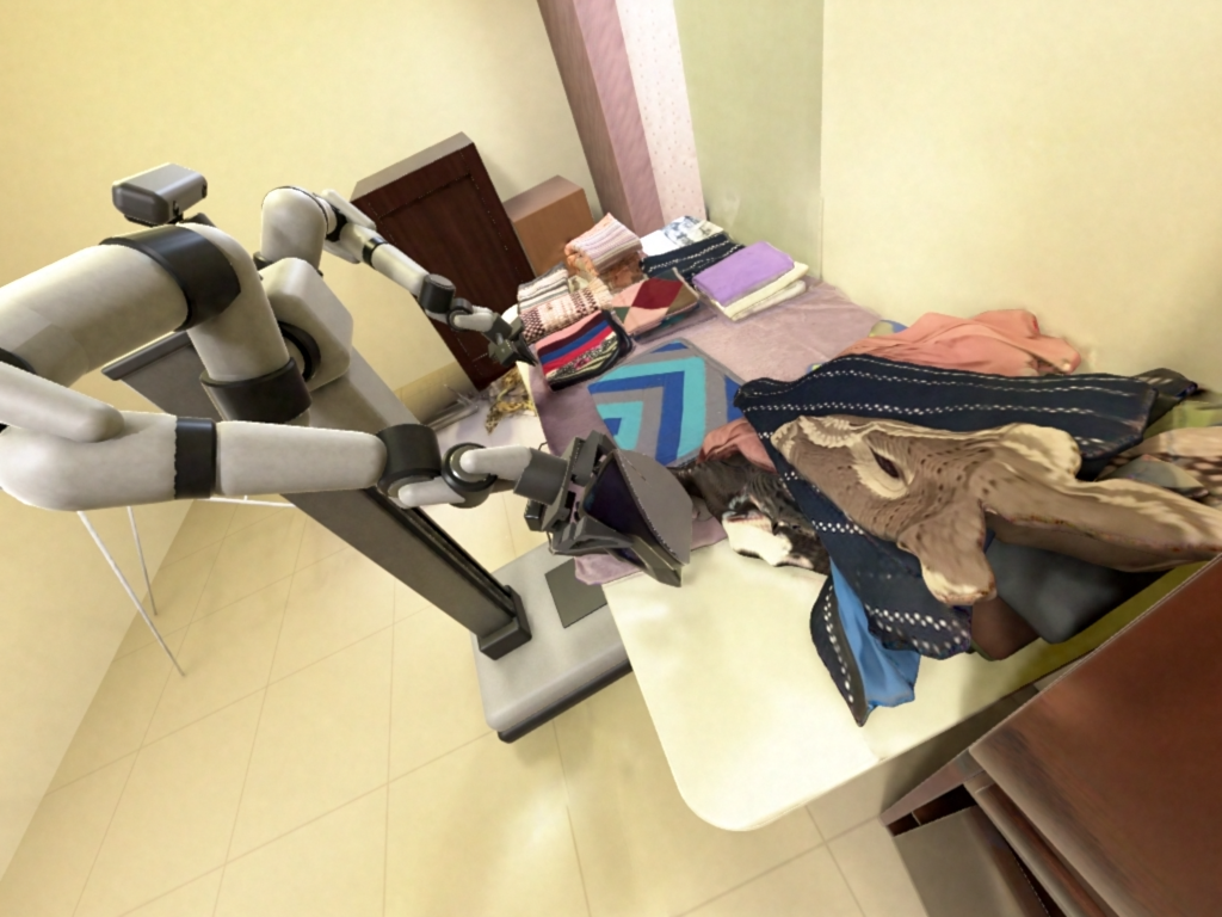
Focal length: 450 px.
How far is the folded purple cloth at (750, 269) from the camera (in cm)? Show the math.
Actual span: about 20.1 cm
Edge pixels: (706, 293), (783, 252)
Span in the image = sqrt((783 - 706)^2 + (293 - 252)^2) = 87 px
Depth = focal length * actual span / span in the image = 450 * 20.1 / 87 = 104.0 cm
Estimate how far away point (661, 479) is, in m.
0.526
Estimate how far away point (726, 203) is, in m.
1.330
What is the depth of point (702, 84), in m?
1.162
